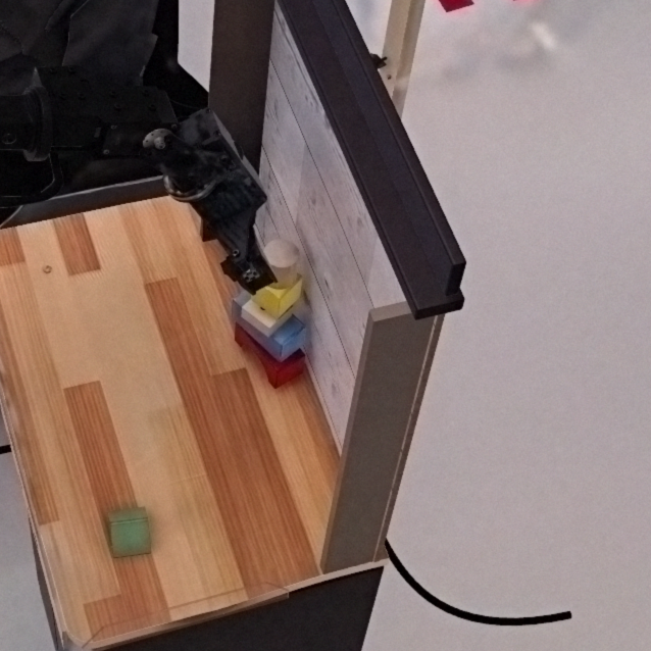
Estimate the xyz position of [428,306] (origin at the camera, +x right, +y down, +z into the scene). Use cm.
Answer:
(6.0, -1.1, 94.4)

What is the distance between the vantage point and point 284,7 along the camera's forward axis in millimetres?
1071

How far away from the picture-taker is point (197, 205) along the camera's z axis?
108.8cm

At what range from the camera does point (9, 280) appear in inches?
53.83

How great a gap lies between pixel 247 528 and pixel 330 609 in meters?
0.10

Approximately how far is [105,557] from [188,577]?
6.5 centimetres

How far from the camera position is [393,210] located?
38.61 inches

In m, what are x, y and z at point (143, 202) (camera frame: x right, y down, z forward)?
(-0.162, -0.109, 1.425)

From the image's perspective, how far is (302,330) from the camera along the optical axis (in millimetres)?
1297

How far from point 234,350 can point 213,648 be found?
0.804 feet

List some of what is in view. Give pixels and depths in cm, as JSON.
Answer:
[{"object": "green block", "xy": [127, 534], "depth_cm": 123.2}, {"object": "red arch block", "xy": [297, 358], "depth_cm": 131.4}]

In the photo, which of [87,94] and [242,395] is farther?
[242,395]

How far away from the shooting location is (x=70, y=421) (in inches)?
51.05

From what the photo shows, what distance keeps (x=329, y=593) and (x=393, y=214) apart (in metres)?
0.41

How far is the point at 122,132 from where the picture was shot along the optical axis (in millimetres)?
1008

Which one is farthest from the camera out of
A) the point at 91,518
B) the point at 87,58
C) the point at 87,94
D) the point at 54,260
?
the point at 87,58

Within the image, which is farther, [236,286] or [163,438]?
[236,286]

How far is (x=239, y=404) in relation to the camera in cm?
131.9
